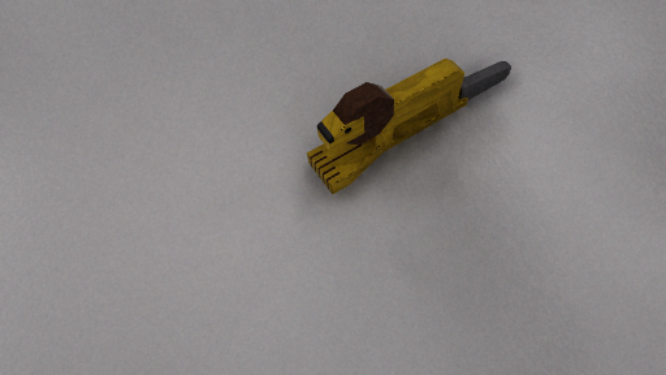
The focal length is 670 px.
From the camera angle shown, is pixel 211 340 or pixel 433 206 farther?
pixel 433 206

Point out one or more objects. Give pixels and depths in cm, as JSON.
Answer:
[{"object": "lion", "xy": [353, 147], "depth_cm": 25.6}]

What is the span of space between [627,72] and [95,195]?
0.727 feet

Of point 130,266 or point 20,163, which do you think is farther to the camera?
point 20,163

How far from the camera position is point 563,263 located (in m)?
0.233

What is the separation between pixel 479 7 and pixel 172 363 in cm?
20.1

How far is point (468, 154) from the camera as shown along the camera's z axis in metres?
0.260

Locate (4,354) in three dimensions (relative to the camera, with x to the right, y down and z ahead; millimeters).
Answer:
(-113, 57, 228)

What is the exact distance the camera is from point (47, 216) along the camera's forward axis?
25.7cm

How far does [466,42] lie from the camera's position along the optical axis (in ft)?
0.953

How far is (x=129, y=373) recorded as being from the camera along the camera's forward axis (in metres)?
0.222

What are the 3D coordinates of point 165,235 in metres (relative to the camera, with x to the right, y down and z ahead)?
(-0.063, 0.018, 0.249)

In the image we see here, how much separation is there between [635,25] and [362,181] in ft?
0.467

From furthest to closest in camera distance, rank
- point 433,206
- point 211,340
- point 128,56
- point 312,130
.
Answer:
point 128,56 → point 312,130 → point 433,206 → point 211,340

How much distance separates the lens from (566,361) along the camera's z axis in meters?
0.215

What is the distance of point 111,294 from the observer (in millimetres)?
238

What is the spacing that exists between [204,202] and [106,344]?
0.062m

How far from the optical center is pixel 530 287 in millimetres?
230
